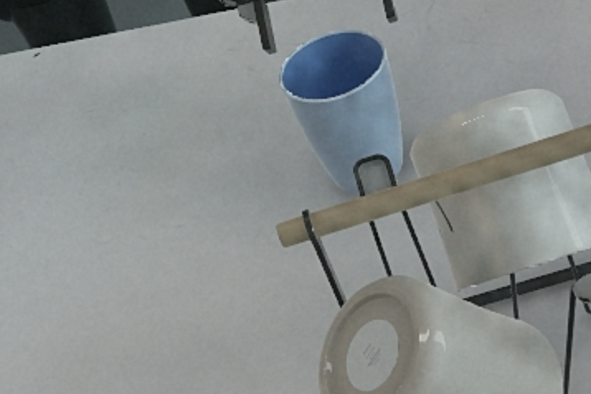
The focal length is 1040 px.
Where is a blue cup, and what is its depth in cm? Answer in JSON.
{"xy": [321, 71], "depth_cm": 78.7}
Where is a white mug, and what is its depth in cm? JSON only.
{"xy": [487, 368], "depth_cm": 50.0}
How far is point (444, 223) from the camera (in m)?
0.575
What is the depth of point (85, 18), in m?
1.315
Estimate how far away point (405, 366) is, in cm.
49.8
